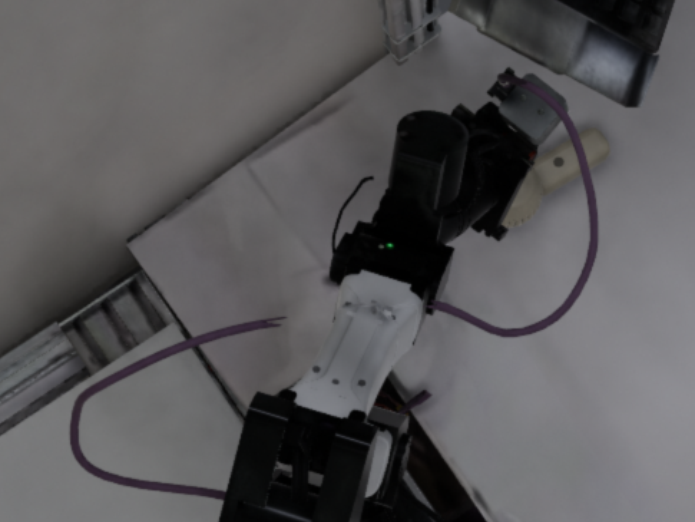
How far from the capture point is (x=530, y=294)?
7.228 ft

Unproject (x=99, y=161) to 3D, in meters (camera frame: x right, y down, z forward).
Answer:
(-0.202, -0.081, 2.053)

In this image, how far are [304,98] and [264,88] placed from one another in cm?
9.2

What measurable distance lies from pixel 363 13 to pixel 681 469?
47.7cm

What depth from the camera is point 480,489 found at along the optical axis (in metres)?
2.16

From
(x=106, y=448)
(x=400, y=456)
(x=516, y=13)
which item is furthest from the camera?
(x=106, y=448)

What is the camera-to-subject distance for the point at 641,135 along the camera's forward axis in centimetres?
223.6

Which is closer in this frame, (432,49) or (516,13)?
(516,13)

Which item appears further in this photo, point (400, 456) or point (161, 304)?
point (161, 304)

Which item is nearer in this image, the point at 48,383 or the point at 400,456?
the point at 400,456

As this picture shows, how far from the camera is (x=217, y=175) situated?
2.27 m

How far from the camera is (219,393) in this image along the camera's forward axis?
2.20m

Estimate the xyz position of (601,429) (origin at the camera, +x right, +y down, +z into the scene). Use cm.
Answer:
(21.9, 14.5, 216.7)

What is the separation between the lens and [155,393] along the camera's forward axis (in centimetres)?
220.6

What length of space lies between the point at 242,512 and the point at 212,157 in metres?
0.52

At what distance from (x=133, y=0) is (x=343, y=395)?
329 millimetres

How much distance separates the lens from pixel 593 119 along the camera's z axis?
2243 millimetres

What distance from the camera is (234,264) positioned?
222.7 centimetres

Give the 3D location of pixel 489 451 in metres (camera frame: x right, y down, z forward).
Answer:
(0.122, 0.164, 2.168)

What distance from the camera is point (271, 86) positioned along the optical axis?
2176 mm

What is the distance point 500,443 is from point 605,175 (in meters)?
0.26

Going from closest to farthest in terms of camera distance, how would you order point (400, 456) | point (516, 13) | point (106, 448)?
point (516, 13) < point (400, 456) < point (106, 448)

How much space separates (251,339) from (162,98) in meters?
0.27
